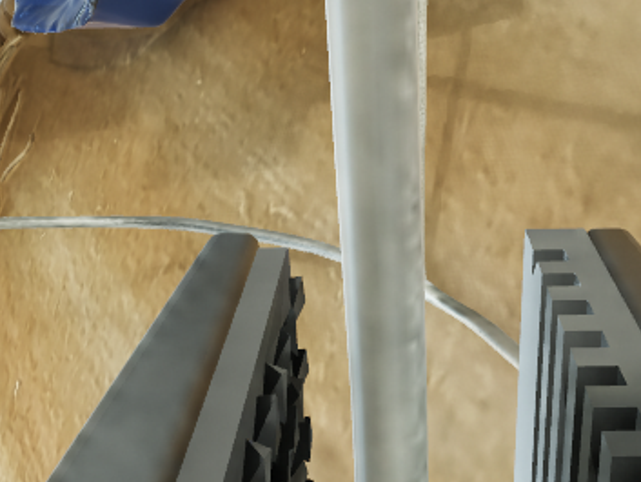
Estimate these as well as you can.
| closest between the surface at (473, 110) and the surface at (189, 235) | surface at (473, 110) |
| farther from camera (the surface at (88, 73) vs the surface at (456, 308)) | surface at (88, 73) |
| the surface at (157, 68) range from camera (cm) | 46 |
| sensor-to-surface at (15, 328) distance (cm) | 48 |
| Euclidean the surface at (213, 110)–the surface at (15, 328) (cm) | 16 |
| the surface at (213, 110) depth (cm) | 41 |
